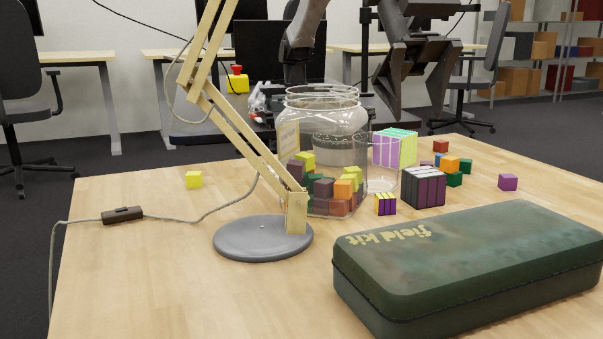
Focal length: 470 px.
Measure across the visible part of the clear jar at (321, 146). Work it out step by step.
True size ≈ 22.4 cm
Endpoints: (321, 84), (321, 217)
Size in the image = 217 − 84 = 133 px
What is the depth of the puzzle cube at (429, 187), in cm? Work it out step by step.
True size ≈ 7.5 cm
Endpoints: (401, 187), (446, 187)
Size in the image = 446 − 401 = 45 px
Distance = focal length × true size ÷ size in the image = 470 × 7.5 ÷ 45 = 78.3 cm
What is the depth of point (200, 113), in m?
1.324
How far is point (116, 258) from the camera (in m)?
0.614
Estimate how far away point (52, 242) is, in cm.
71.2
